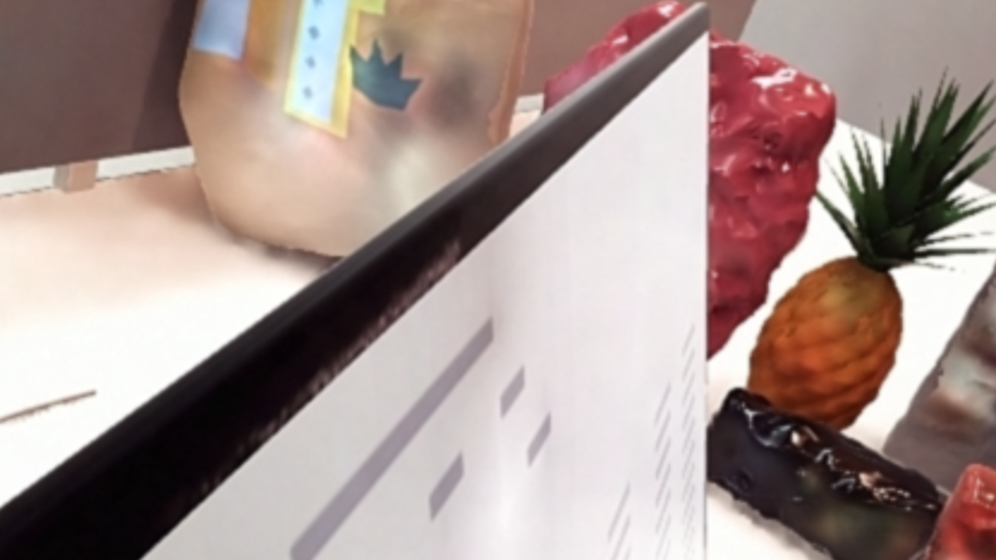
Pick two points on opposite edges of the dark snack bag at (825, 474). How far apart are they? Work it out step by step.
True span ≈ 5.7 cm
Edges: (792, 532), (847, 437)
Apparent span = √((847 - 792)² + (532 - 437)²) = 110 px
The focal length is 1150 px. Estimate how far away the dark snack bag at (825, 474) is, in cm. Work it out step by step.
Distance = focal length × true span / apparent span = 1150 × 5.7 / 110 = 59.6 cm
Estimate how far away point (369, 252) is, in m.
0.125
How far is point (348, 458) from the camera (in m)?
0.117
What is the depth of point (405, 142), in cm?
61.2
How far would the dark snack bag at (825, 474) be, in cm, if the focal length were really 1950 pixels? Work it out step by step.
Distance = focal length × true span / apparent span = 1950 × 5.7 / 110 = 101.0 cm
